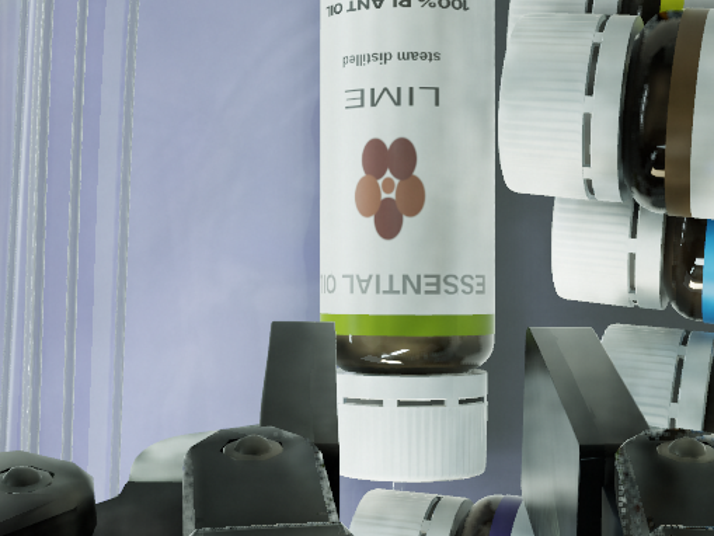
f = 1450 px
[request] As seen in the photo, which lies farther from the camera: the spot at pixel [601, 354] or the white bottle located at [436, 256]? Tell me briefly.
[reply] The white bottle located at [436, 256], it's more distant.
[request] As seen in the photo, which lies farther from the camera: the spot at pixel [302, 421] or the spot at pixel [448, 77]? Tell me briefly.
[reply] The spot at pixel [448, 77], it's more distant.
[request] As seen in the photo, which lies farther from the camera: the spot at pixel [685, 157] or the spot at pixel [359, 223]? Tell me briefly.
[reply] The spot at pixel [359, 223], it's more distant.
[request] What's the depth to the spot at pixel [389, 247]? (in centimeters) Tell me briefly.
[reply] The depth is 19 cm.
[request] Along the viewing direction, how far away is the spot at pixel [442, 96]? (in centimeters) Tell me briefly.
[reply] That's 19 cm.
